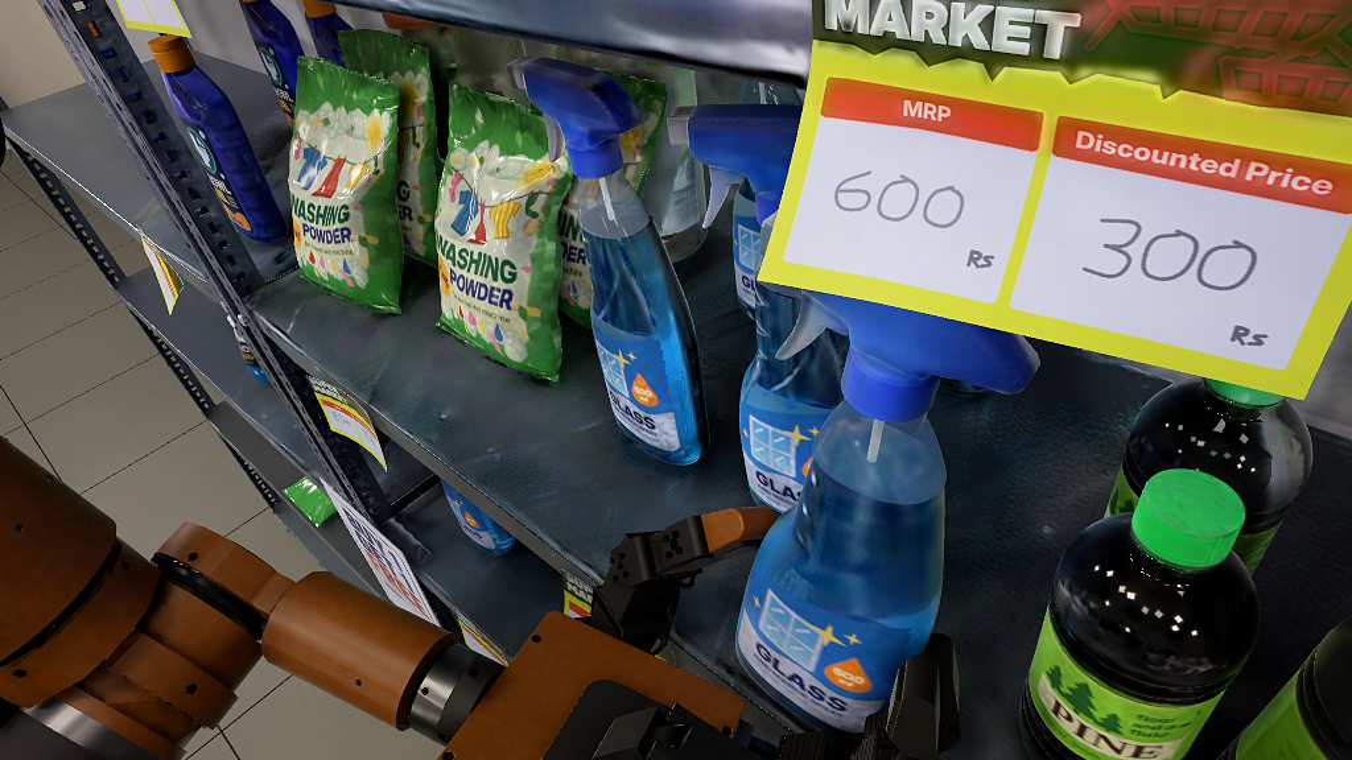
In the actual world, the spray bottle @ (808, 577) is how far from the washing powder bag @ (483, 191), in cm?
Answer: 44.2 centimeters.
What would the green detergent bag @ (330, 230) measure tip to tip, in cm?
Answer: 22.2 centimeters.
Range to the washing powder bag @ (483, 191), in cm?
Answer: 63.8 centimeters.
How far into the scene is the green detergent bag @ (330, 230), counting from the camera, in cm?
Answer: 75.1 centimeters.
